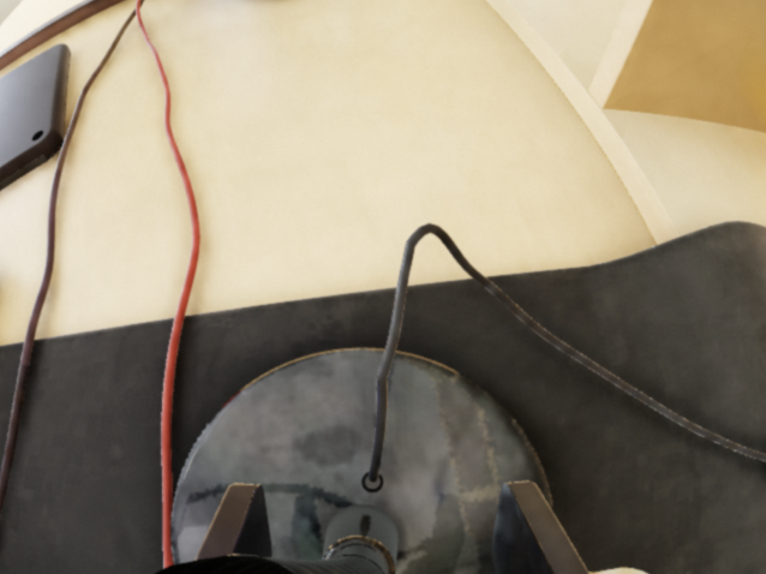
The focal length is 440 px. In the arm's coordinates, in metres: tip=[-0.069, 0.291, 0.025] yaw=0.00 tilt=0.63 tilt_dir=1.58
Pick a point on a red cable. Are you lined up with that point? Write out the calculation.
Red cable: pixel (167, 384)
Going straight down, the gripper lands at: (381, 518)
Offset right in the image ~ -0.077 m
Offset up in the image ~ 0.043 m
Image right, in the arm's axes = (cos(yaw), sin(yaw)) = (cos(0.00), sin(0.00)) = (1.000, 0.000)
Image up, in the arm's axes = (-sin(yaw), cos(yaw)) = (0.000, 1.000)
Move = offset right * image right + offset up * image up = -0.077 * (1.000, 0.000) + 0.043 * (0.000, 1.000) = (-0.077, 0.043) m
Goal = tip + move = (-0.069, 0.291) + (-0.077, 0.043) = (-0.146, 0.334) m
Distance to move = sqrt((-0.077)**2 + 0.043**2) = 0.088 m
Lined up (within 0.02 m)? 0.088 >= 0.02, so no
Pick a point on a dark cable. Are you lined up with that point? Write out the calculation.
Dark cable: pixel (16, 413)
Going straight down, the gripper lands at: (381, 518)
Offset right in the image ~ -0.155 m
Offset up in the image ~ 0.026 m
Image right, in the arm's axes = (cos(yaw), sin(yaw)) = (cos(0.00), sin(0.00)) = (1.000, 0.000)
Image up, in the arm's axes = (-sin(yaw), cos(yaw)) = (0.000, 1.000)
Move = offset right * image right + offset up * image up = -0.155 * (1.000, 0.000) + 0.026 * (0.000, 1.000) = (-0.155, 0.026) m
Goal = tip + move = (-0.069, 0.291) + (-0.155, 0.026) = (-0.224, 0.317) m
Distance to move = sqrt((-0.155)**2 + 0.026**2) = 0.157 m
Lined up (within 0.02 m)? 0.157 >= 0.02, so no
